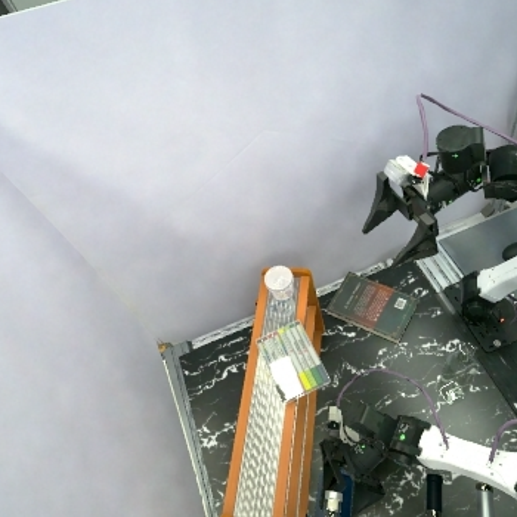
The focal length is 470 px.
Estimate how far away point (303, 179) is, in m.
0.963
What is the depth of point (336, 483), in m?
0.926
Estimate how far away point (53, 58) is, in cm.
62.9
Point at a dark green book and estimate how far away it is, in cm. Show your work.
Location: (355, 293)
Endpoints: (336, 291), (409, 322)
Size in the image = √((409 − 336)² + (322 − 291)²) = 79 px
True size ≈ 20.9 cm
Depth = focal length × true size ÷ size in the image = 470 × 20.9 ÷ 79 = 124.3 cm
